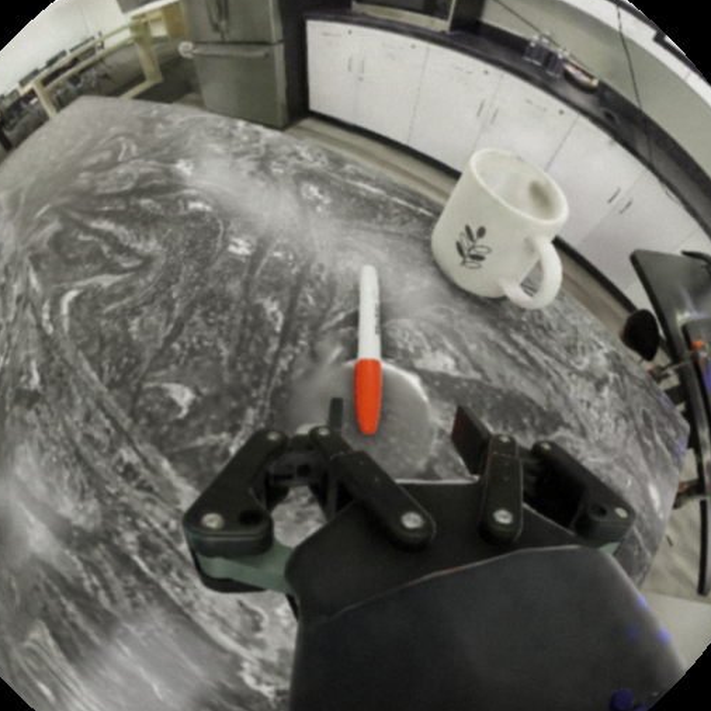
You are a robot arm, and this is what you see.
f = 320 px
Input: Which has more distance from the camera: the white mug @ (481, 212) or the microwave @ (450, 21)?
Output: The microwave
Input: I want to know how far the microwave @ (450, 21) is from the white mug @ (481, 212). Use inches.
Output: 72.4 in
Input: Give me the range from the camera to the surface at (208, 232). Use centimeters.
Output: 28.7 cm
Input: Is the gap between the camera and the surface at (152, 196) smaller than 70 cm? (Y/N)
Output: Y
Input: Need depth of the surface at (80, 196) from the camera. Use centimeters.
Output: 30.9 cm
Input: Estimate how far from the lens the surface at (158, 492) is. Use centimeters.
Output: 20.1 cm
